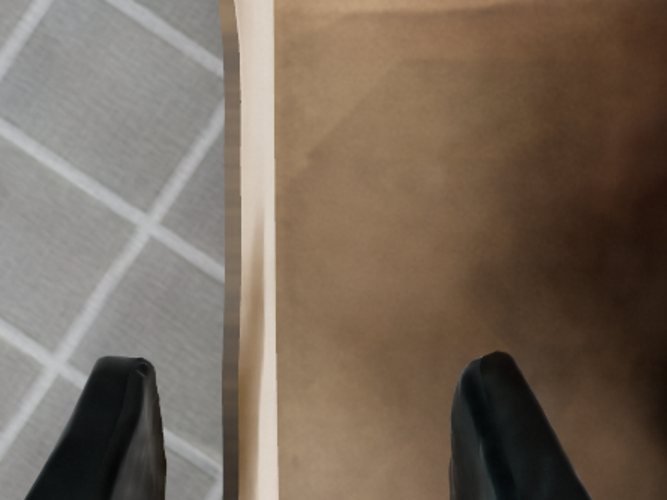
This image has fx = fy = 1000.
1. For my depth test, please say which of pixel (627, 343) and pixel (99, 397) is the farther object.
Pixel (627, 343).
2. Order pixel (483, 259) and pixel (233, 249) by distance to the camera: which is closest?
Pixel (233, 249).
3. For this image, determine the depth of pixel (321, 195). Answer in centimeters. A rough figure will do.
About 22 centimeters.
4. Pixel (60, 377) closer than 10 centimeters to the lens? Reply YES or NO.
NO.
5. Roughly how far is pixel (233, 249) from pixel (627, 343) in the actual scene? Answer in centimeters. A rough figure will do.
About 15 centimeters.
6. What's the camera's distance to pixel (303, 62)? Answer in centimeters. A rough figure will do.
About 22 centimeters.
